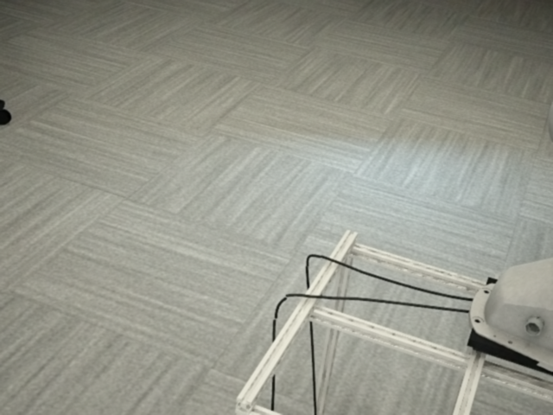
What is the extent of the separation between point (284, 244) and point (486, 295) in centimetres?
138.9

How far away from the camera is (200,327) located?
218.4 centimetres

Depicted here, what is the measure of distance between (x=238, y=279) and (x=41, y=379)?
65.7 centimetres

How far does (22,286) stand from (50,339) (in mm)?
243

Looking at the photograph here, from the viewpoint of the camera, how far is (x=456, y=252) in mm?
2651

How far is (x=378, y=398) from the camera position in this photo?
2.023 meters

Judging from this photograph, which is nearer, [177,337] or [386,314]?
[177,337]

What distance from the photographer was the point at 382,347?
2.195m

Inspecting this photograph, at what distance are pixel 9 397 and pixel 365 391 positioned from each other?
85.7cm

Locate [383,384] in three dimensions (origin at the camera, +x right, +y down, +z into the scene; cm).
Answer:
(27.1, 44.9, 206.8)

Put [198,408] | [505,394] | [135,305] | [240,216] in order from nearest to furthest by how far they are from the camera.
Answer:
[198,408] → [505,394] → [135,305] → [240,216]

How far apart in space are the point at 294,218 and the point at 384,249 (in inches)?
12.73

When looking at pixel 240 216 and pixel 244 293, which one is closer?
pixel 244 293

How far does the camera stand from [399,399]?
2026 millimetres

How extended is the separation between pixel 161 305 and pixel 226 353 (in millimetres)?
258

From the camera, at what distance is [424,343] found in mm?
1190

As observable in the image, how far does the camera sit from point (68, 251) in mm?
2420

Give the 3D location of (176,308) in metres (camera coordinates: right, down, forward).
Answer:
(-0.275, 0.277, 2.243)

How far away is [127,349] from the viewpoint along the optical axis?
2.076 meters

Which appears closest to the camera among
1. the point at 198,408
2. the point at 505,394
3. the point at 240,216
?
the point at 198,408

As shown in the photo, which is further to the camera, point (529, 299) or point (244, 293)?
point (244, 293)

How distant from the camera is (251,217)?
8.850 ft

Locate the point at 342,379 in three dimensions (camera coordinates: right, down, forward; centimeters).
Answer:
(16.8, 43.7, 206.6)
